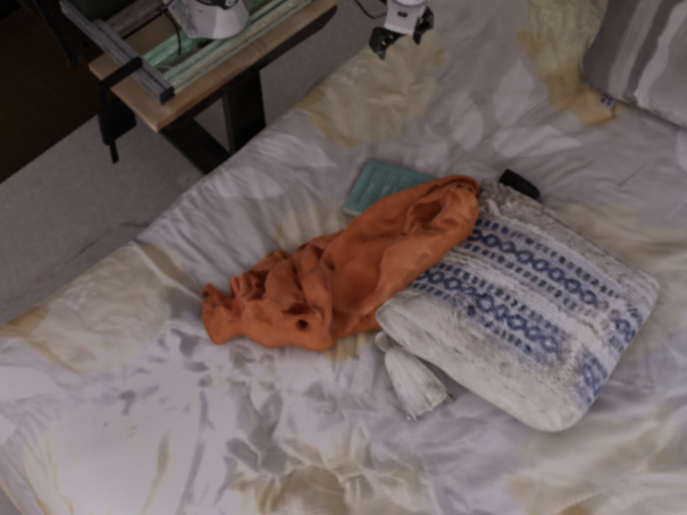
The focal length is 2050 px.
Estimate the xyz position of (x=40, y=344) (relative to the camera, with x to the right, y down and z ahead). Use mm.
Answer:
(-661, 189, 4475)

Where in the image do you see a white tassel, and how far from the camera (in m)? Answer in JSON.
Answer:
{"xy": [420, 389], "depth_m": 4.384}

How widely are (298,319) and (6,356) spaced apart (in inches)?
25.30

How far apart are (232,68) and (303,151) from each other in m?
0.279

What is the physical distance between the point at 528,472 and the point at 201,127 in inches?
65.73

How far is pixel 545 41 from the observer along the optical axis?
4.912 metres

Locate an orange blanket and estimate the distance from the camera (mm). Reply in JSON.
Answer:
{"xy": [282, 307], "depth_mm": 4430}

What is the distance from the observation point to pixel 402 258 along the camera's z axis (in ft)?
14.682

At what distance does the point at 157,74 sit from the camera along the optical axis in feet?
15.750

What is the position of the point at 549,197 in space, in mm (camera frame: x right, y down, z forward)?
(472, -137, 4693)

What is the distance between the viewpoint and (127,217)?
5489mm

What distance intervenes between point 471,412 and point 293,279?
1.603 ft

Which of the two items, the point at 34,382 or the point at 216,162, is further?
the point at 216,162

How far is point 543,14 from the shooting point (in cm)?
494.9

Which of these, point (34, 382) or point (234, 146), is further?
point (234, 146)

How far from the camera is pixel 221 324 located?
446.9 centimetres

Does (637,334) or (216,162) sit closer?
(637,334)

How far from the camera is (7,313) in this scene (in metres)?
5.328

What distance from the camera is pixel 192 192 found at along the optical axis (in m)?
4.717
